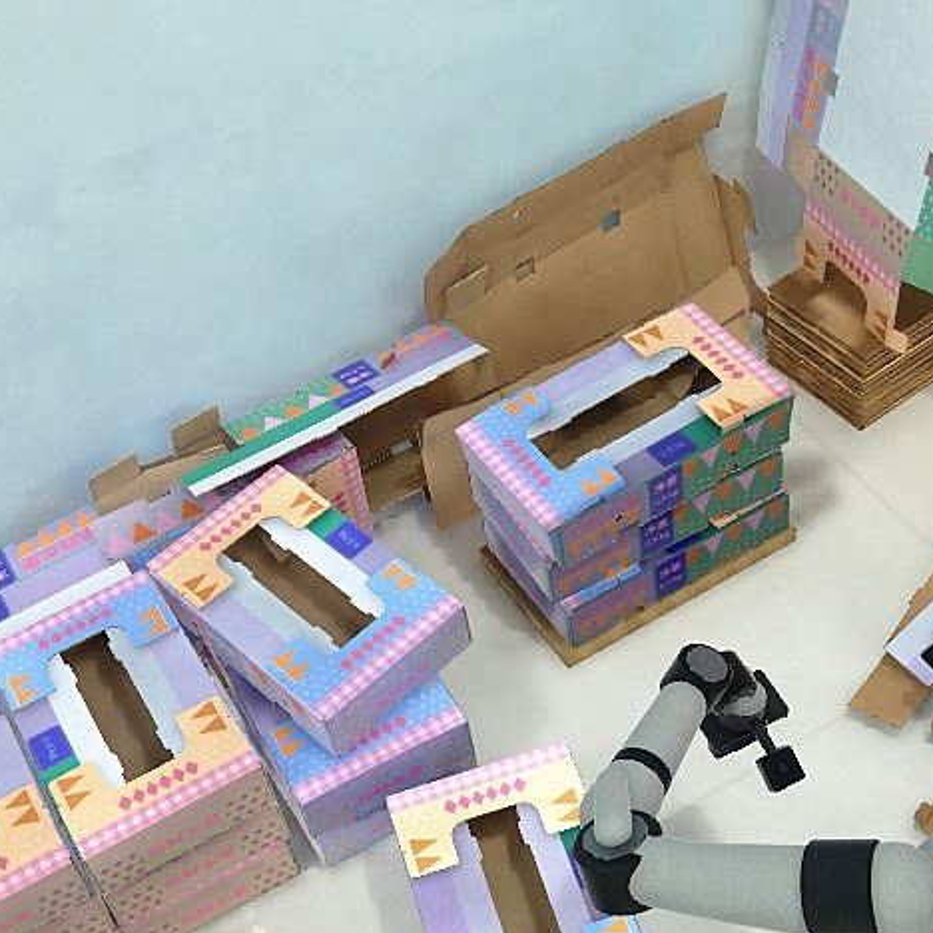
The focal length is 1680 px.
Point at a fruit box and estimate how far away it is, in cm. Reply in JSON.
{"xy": [513, 884], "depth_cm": 218.6}
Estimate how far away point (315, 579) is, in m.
2.425
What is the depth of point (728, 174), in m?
2.883
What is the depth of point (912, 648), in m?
2.391
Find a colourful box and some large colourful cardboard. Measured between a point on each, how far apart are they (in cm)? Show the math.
Colourful box: at (296, 581), depth ≈ 242.7 cm
Large colourful cardboard: at (902, 70), depth ≈ 236.4 cm
Offset in the image plane ≈ 111.8 cm
Depth offset = 242.7 - 236.4 = 6.3 cm
Total distance = sqrt(offset in the image plane^2 + depth offset^2) = sqrt(111.8^2 + 6.3^2) = 112.0 cm
